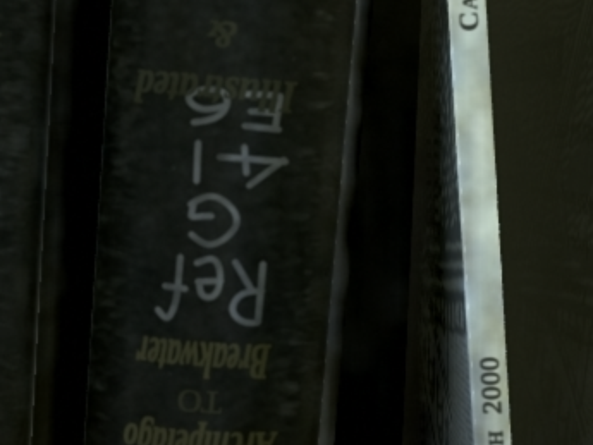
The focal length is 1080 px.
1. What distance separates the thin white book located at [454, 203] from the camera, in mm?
It's about 181mm away.
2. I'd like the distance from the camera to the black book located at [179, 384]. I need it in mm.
Maybe 171mm.
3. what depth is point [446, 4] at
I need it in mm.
Roughly 175mm.
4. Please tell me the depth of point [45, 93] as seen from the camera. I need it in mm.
That's 163mm.
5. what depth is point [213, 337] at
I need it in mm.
The depth is 170mm.
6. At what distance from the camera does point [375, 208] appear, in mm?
It's roughly 399mm from the lens.
